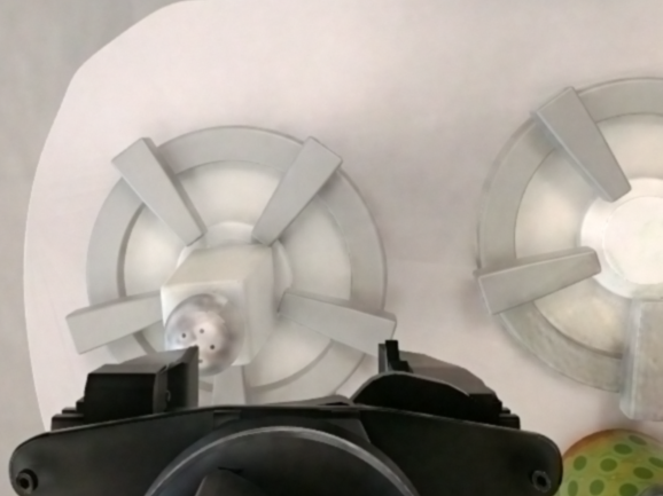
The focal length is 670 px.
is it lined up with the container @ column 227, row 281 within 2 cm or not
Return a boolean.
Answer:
False
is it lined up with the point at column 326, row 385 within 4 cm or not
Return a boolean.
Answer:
True
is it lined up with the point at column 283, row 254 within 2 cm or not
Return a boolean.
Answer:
False
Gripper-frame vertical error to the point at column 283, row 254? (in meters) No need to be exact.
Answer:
Up: 0.04 m.
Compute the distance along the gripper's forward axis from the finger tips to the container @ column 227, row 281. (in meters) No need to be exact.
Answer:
Roughly 0.04 m.
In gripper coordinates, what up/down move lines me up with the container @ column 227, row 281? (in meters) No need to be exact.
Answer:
Up: 0.03 m.
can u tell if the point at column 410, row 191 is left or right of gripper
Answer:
Right.
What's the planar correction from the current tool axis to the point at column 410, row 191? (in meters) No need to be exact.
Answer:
Right: 0.05 m, then up: 0.06 m.
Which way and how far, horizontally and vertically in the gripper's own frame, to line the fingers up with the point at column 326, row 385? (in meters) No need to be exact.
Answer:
Right: 0.01 m, then down: 0.02 m.
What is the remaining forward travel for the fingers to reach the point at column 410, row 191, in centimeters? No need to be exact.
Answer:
Roughly 9 cm.
